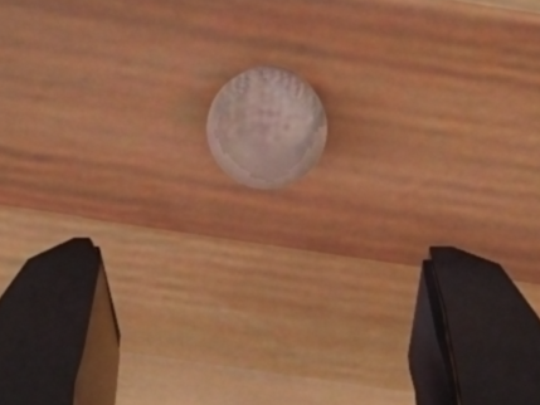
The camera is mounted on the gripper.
From the viewpoint of this photo, pixel 142,200 is 7 inches away.
distance from pixel 263,223 to pixel 534,315 is roughly 4 inches
The camera is separated from pixel 262,97 by 5 inches.
The 3D distance between pixel 205,176 and pixel 325,352 comes to 2 inches.
The camera sees pixel 205,176 at a depth of 7 inches.
